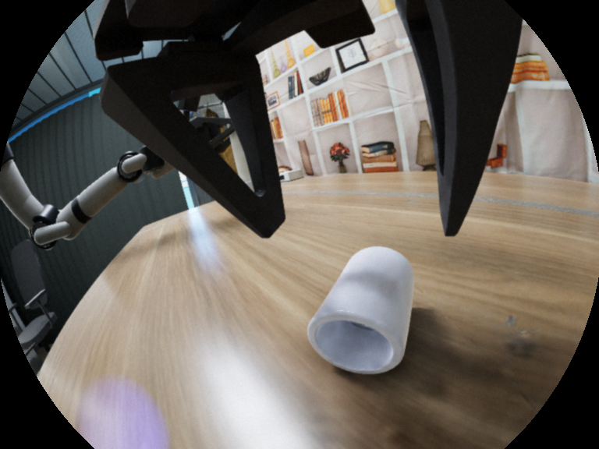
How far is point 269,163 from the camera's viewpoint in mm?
78

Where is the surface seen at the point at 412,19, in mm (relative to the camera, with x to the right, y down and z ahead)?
(32, -58, 33)

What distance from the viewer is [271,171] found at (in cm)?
7.8

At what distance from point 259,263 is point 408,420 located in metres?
0.156

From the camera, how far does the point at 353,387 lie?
0.056m

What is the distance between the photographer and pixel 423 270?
11.0 cm

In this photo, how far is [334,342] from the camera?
0.070 m

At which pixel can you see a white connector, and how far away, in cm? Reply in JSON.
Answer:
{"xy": [384, 290], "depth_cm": 6.0}

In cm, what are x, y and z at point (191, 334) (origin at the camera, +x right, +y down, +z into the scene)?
(-6.2, 6.3, 9.7)

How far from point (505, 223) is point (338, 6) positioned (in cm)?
20.5

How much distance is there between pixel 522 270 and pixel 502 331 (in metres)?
0.056

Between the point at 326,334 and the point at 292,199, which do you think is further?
the point at 292,199

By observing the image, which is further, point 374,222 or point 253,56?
point 374,222

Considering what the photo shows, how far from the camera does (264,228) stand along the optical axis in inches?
2.92

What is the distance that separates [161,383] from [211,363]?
0.030 m

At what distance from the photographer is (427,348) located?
6.1cm

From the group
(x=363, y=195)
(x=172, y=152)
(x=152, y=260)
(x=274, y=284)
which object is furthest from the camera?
(x=363, y=195)

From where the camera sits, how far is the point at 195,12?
0.027m
